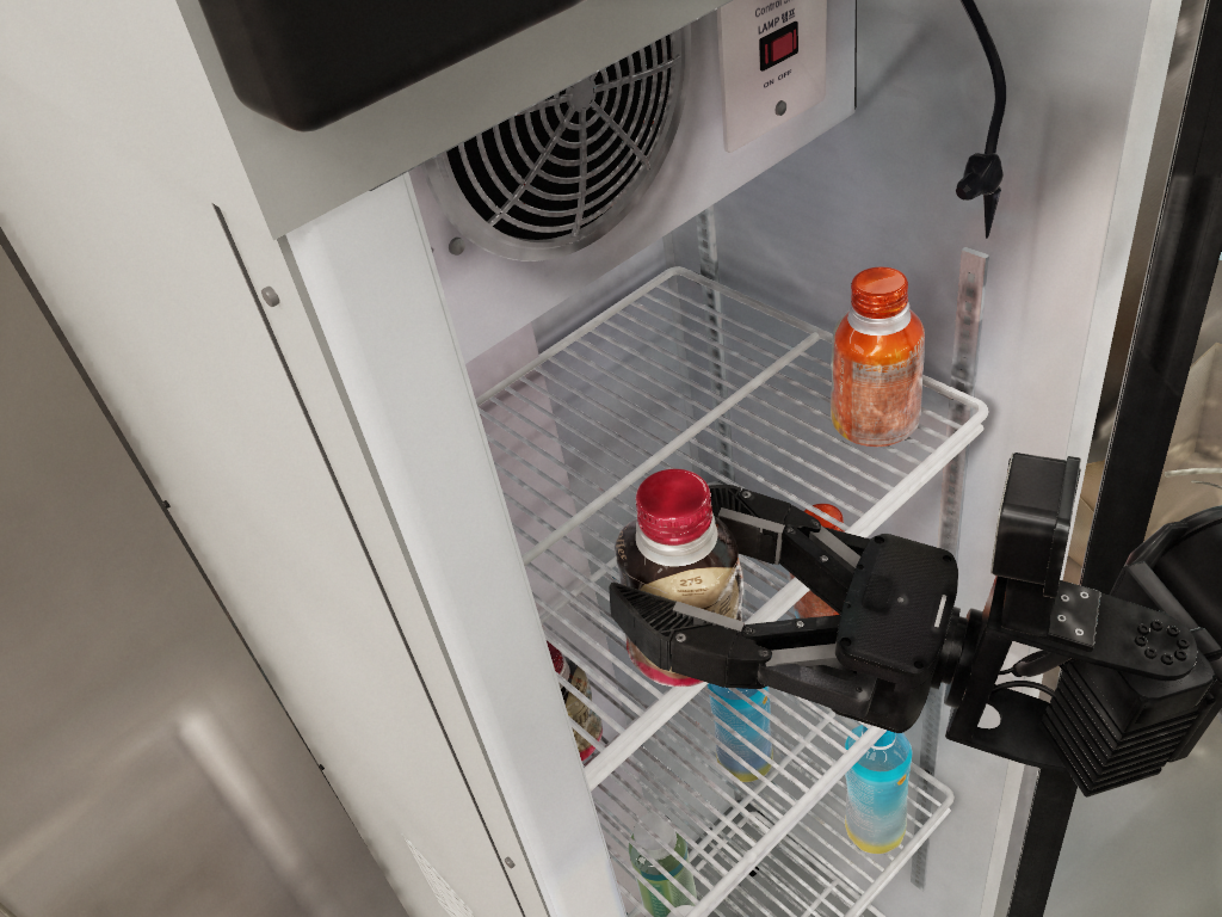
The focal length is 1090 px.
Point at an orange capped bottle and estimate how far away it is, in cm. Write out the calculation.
Location: (869, 381)
Endpoints: (832, 374), (922, 374)
Apparent size = 922 − 832 = 90 px
Real size ≈ 6.3 cm
Distance = focal length × real size ÷ apparent size = 1090 × 6.3 ÷ 90 = 76.3 cm
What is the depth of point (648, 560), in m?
0.558
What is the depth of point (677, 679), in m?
0.600
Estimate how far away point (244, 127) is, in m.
0.278
